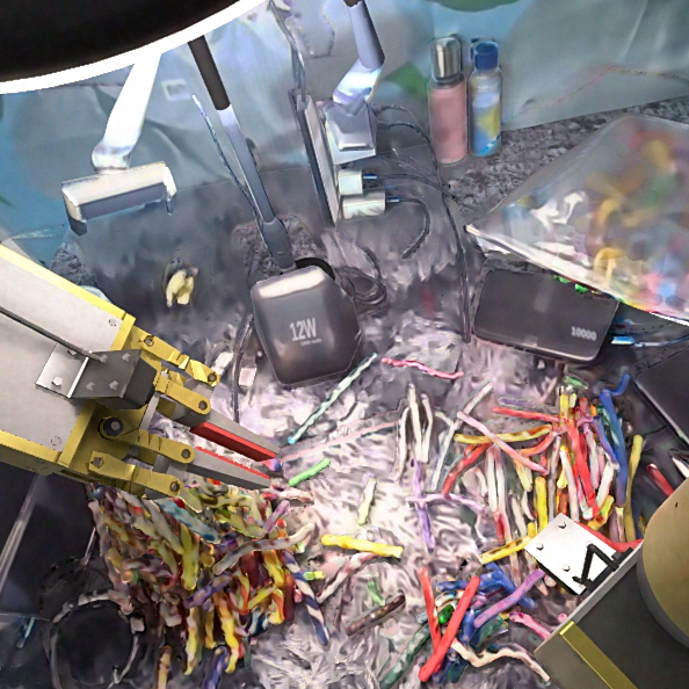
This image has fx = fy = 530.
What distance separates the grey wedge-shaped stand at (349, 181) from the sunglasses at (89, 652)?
19.4 inches

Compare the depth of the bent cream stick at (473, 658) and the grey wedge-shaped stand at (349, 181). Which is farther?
The grey wedge-shaped stand

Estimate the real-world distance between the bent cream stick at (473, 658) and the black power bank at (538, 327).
10.5 inches

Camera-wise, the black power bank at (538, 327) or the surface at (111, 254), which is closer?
The black power bank at (538, 327)

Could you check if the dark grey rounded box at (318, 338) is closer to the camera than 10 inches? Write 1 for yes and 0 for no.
0

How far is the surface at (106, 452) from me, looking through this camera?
11.1 inches

